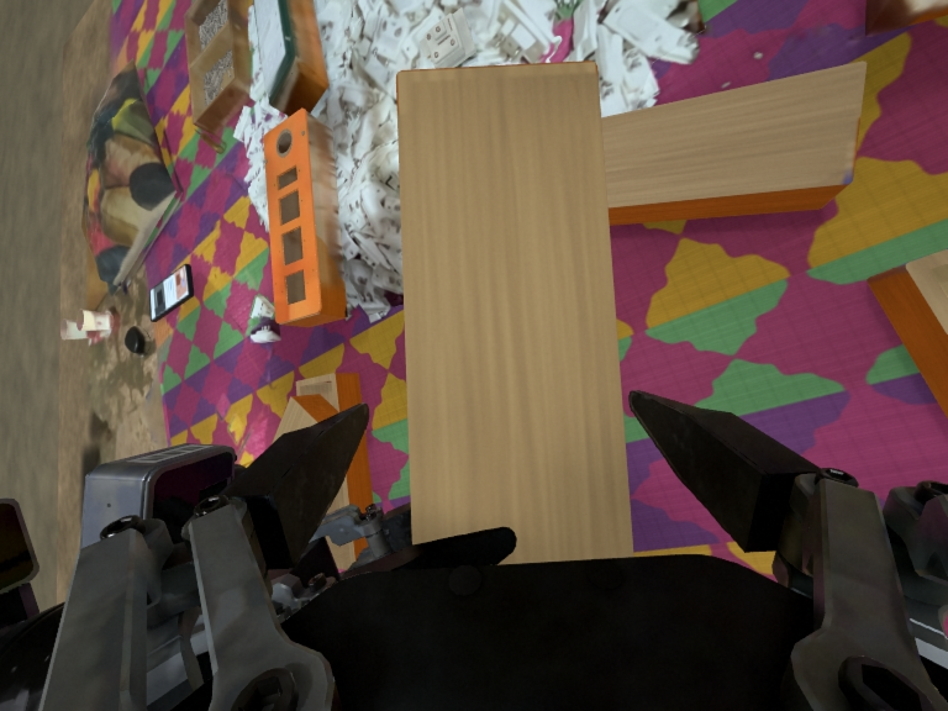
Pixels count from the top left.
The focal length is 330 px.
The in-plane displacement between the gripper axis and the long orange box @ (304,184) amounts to 20 centimetres left and 13 centimetres up.
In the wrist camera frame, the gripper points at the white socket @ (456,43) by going up.
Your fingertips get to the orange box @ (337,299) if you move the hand 17 centimetres left, 0 centimetres up and 26 centimetres forward.
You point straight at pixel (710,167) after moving 16 centimetres right and 12 centimetres up.
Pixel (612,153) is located 25 centimetres from the end effector's fingertips.
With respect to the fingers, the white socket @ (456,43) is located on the left.
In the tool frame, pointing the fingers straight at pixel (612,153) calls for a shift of 10 centimetres right and 13 centimetres up.
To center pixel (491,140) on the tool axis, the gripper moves 0 centimetres left and 10 centimetres up.
